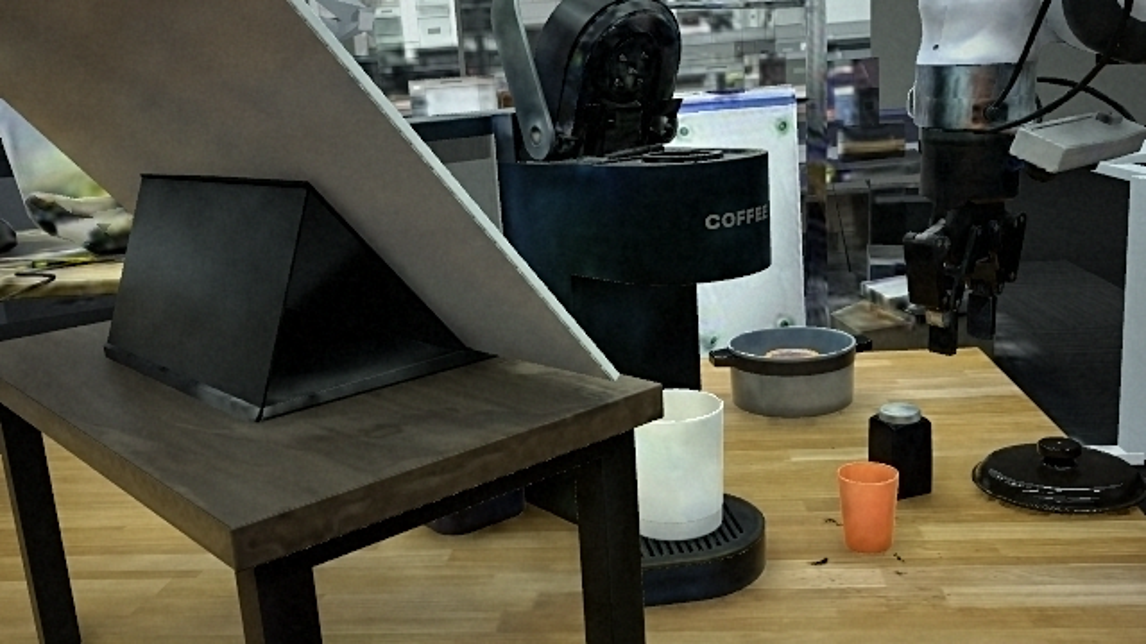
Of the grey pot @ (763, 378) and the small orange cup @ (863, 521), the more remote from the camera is the grey pot.
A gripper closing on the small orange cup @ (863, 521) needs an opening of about 36 mm.
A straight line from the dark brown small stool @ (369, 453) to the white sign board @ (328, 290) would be 186 mm long.
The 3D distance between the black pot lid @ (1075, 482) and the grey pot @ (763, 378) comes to 305 mm.
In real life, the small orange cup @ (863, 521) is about 64 mm long.
